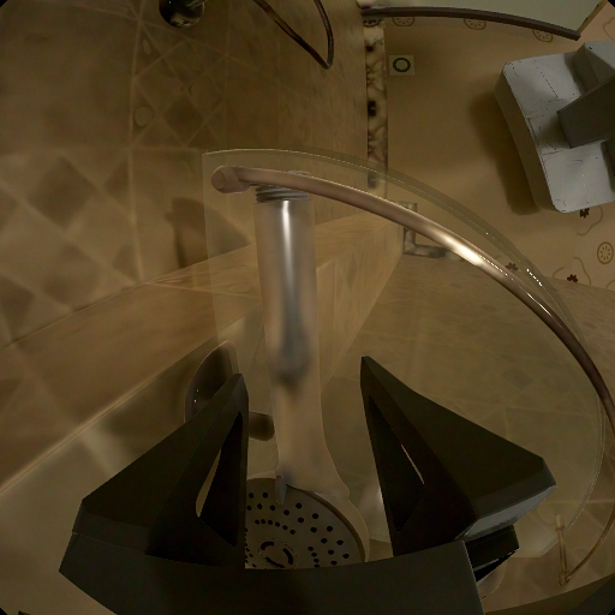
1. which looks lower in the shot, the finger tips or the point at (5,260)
the finger tips
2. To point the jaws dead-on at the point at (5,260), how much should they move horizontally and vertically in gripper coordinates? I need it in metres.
left: 0.216 / up: 0.041
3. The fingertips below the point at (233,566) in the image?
no
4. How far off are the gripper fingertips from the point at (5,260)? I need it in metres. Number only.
0.229
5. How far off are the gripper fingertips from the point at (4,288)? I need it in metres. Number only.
0.227
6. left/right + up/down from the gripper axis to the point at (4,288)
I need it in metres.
left: 0.219 / up: 0.022
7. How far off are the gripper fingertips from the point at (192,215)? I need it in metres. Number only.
0.281
